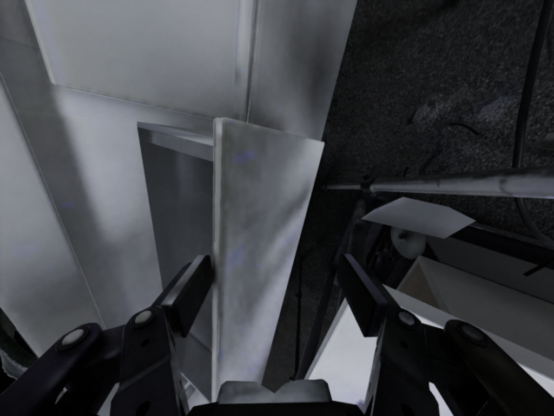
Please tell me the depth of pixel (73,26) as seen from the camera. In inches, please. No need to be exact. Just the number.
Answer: 4
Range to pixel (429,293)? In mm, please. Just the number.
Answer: 308
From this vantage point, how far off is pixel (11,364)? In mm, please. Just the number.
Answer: 186
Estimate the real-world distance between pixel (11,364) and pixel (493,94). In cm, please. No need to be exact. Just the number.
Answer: 121
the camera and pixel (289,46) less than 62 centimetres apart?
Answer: Yes.
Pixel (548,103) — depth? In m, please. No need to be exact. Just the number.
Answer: 0.50
